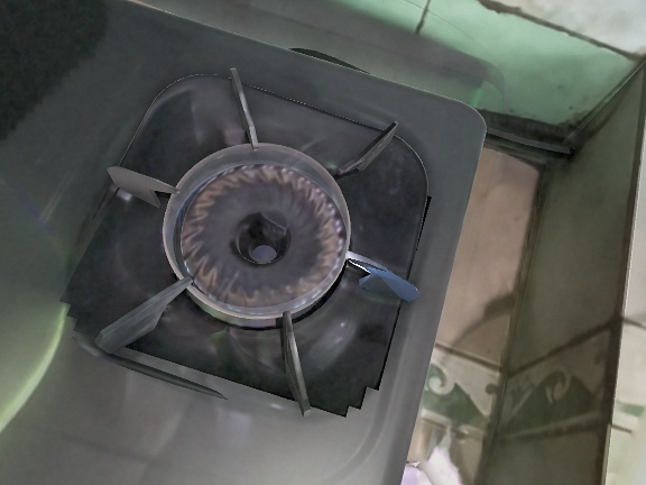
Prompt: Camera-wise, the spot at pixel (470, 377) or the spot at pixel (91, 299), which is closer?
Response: spot at pixel (91, 299)

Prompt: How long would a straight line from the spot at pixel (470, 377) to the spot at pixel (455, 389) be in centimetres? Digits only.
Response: 1.9

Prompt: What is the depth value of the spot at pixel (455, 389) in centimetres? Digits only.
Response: 53.5

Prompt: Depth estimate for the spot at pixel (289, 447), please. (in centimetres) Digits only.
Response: 34.1

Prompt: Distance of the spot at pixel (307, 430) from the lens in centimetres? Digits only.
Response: 34.5

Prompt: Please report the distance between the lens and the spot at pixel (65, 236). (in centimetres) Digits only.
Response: 37.5

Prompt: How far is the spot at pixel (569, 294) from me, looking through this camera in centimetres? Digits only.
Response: 46.8

